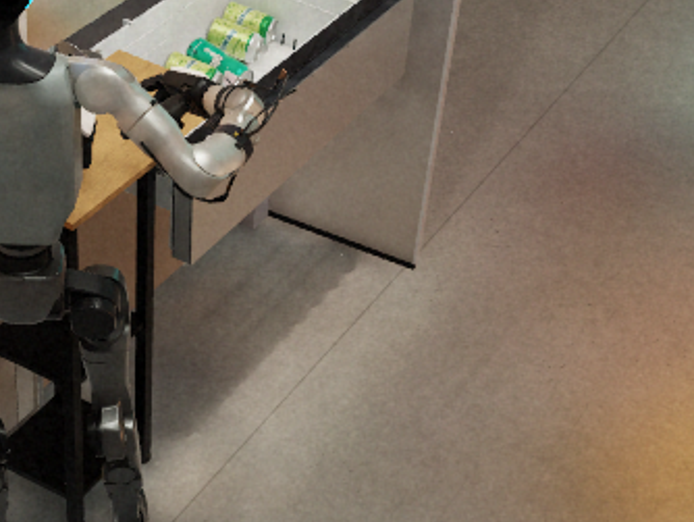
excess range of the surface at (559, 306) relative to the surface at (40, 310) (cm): 126
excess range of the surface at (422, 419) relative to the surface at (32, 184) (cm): 108
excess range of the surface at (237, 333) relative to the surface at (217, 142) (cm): 122
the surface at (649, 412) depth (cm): 342
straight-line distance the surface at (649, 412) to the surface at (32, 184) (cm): 170
